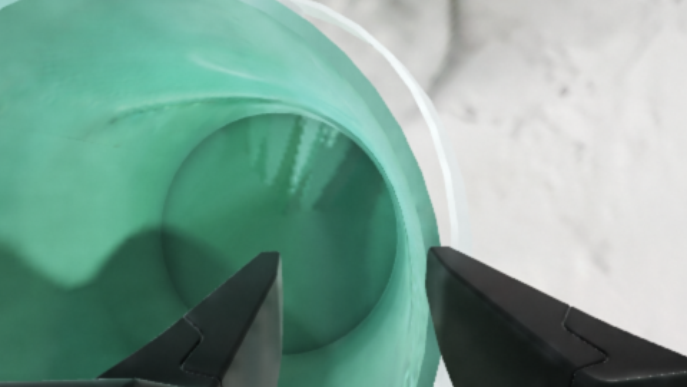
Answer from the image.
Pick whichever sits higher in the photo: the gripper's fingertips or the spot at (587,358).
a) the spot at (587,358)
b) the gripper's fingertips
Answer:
b
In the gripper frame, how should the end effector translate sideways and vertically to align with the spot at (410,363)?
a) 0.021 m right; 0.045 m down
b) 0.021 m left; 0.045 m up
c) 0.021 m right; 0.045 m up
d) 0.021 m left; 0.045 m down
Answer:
a
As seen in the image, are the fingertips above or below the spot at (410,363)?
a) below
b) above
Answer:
b
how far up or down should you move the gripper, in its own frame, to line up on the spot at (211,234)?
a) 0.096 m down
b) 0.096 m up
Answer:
a
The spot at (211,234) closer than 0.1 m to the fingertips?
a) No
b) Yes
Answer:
a
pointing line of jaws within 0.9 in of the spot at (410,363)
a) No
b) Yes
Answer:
a
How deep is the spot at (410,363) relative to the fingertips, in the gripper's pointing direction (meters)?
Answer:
0.026 m
